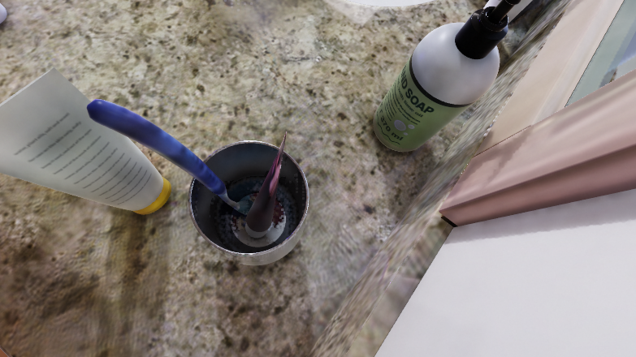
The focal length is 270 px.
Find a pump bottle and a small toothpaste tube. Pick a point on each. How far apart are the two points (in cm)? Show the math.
Pump bottle: at (430, 93), depth ≈ 22.1 cm
Small toothpaste tube: at (257, 212), depth ≈ 21.3 cm
Difference across the image ≈ 16.9 cm
Depth difference = 22.1 − 21.3 = 0.8 cm
Total distance = √(difference across the image² + depth difference²) = √(16.9² + 0.8²) = 16.9 cm
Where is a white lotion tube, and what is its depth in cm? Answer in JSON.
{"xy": [38, 141], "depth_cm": 14.8}
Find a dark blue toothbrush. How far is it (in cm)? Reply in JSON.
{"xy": [104, 115], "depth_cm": 10.4}
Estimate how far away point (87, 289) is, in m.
0.255
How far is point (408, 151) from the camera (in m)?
0.313
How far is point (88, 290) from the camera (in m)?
0.255
